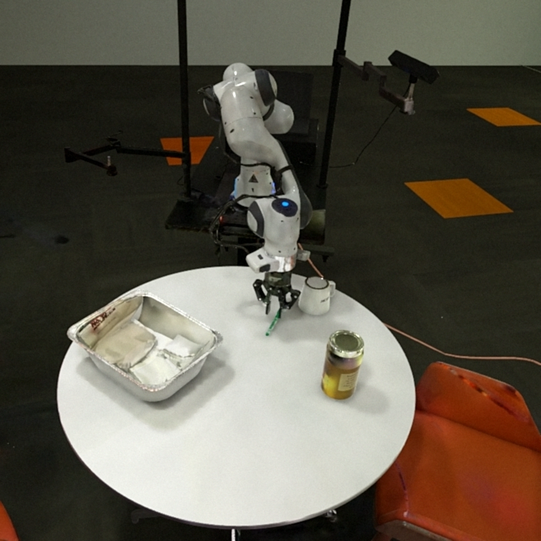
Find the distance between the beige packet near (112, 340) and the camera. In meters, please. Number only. 1.34
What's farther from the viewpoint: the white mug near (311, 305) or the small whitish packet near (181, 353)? white mug
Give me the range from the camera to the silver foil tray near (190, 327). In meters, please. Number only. 1.36
